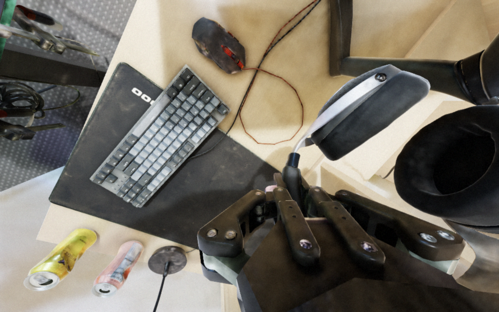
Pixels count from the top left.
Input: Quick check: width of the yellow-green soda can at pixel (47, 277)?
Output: 2.6 inches
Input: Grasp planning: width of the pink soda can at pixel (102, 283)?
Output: 2.3 inches
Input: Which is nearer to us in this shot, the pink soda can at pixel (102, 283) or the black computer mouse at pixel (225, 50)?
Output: The black computer mouse
